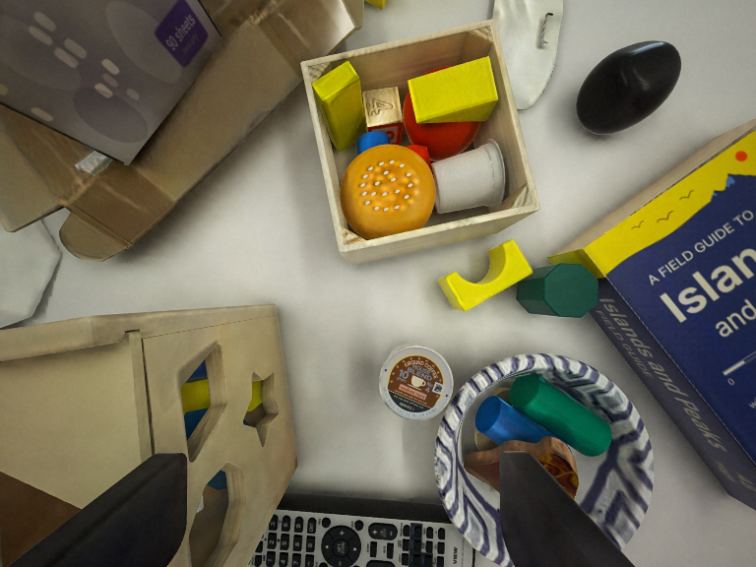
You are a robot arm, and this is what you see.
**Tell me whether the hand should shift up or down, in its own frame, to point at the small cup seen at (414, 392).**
Down.

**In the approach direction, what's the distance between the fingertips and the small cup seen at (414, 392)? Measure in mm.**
About 105 mm.

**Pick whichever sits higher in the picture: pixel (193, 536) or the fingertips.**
The fingertips.

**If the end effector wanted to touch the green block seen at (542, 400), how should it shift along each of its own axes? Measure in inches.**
Right: 4.8 in; down: 1.2 in; forward: 4.3 in.

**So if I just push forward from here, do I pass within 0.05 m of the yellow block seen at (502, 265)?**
Nope.

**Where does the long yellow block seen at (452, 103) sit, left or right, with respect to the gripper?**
Right.

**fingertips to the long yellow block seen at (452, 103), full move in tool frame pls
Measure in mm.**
Right: 57 mm; up: 169 mm; forward: 101 mm.

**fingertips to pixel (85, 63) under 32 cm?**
Yep.

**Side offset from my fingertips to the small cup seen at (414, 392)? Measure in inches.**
Right: 1.3 in.

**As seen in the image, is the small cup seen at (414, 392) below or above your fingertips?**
Above.

